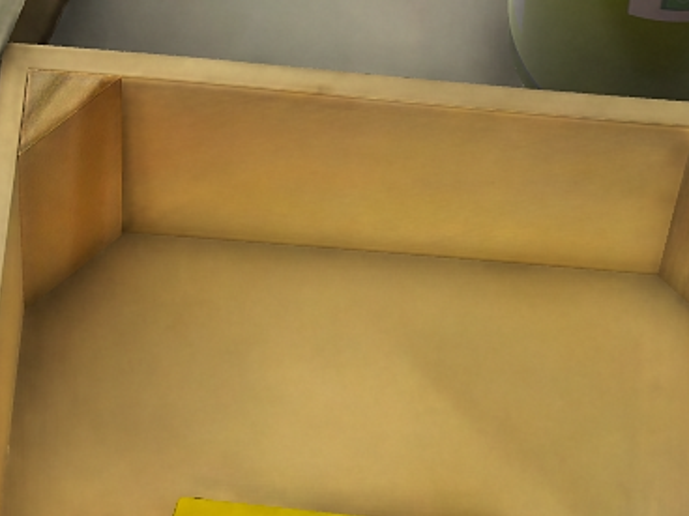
Let me know the depth of the spot at 399,70. Give it in centimetres.
About 82.6 cm from the camera.
Range to the spot at 117,515 (centimetres)?
Depth: 78.4 cm.
Give an estimate of the distance between the spot at 117,515 and the spot at 498,176. Give it in centimetres.
About 8.6 cm.
How far away from the viewer does the spot at 369,380 sit (centimetres)?
Close to 79.7 cm.
Can you tell if the spot at 512,167 is more than 50 cm away from the camera? Answer yes or no.
Yes.
